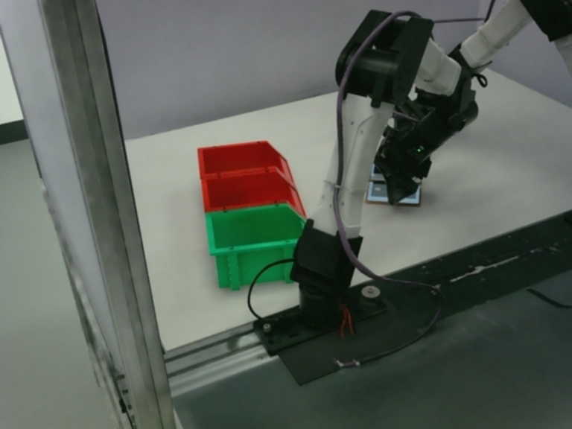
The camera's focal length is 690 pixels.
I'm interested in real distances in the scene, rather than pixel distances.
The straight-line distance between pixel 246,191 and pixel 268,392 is 46.1 centimeters.
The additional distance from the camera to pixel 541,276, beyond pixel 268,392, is 18.1 centimeters.
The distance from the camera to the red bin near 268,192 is 129.9 centimeters.
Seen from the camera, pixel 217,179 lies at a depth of 126.7 centimeters.
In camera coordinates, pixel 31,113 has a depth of 126.7 centimeters.
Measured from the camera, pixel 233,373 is 96.1 centimeters away.
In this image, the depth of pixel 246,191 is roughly 129.0 centimeters.
